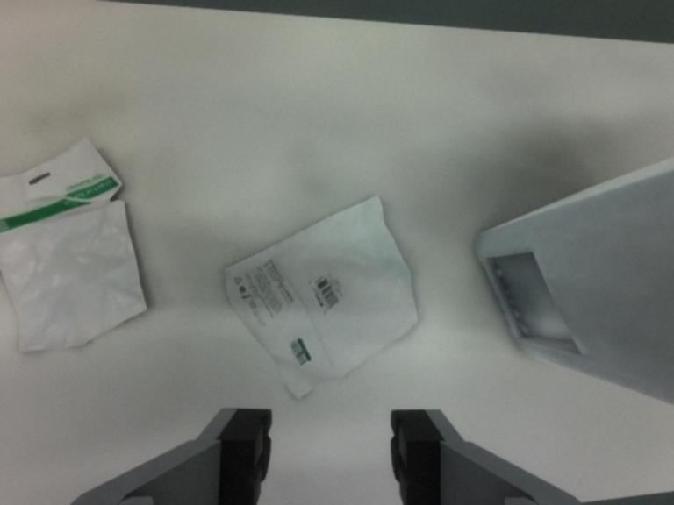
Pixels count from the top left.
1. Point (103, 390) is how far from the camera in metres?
~0.258m
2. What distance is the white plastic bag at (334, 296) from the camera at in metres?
~0.276m
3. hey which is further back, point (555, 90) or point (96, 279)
point (555, 90)
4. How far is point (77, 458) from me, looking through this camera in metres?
~0.249m
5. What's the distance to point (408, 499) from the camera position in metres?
~0.062m
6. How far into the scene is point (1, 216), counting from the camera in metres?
~0.259m
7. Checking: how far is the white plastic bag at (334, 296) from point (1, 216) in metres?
~0.348m
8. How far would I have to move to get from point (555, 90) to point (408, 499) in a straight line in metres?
~0.496m
